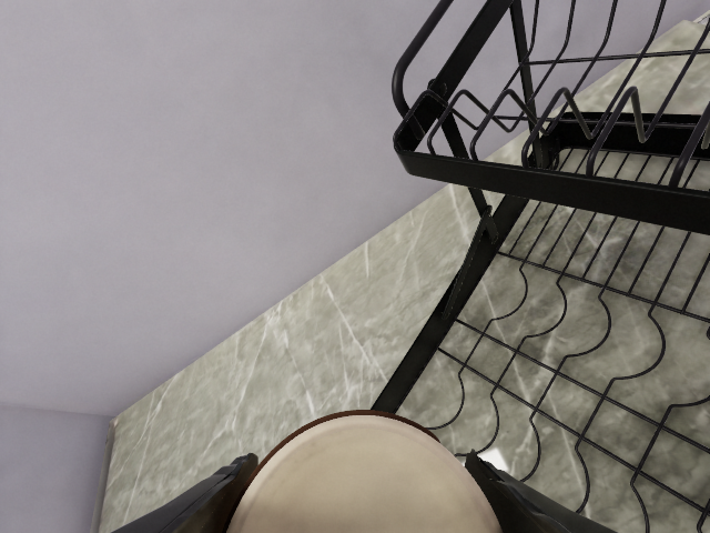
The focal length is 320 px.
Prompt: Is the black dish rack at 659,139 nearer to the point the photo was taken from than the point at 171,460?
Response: yes

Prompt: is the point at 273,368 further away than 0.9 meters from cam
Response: no

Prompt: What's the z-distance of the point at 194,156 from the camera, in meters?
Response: 0.342 meters

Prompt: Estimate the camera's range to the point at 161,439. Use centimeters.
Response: 55.3 centimeters

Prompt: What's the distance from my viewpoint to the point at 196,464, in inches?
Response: 19.1 inches

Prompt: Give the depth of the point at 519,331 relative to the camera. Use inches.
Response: 13.1 inches

